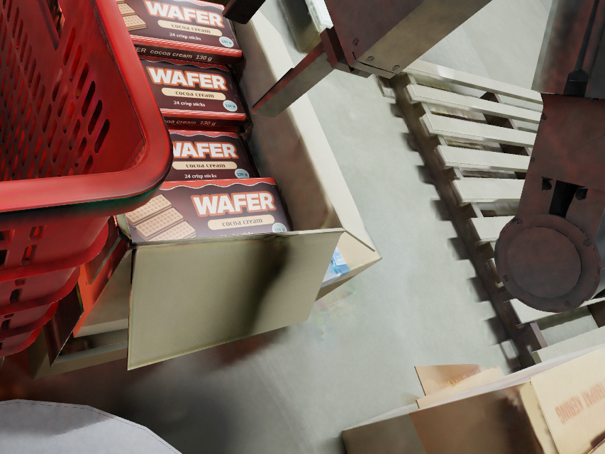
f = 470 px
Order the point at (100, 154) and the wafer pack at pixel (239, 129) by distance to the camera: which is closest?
The point at (100, 154).
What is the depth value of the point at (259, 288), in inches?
Approx. 18.4 in.
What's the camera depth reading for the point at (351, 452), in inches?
Approx. 36.0 in.
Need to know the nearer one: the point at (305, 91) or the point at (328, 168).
The point at (305, 91).
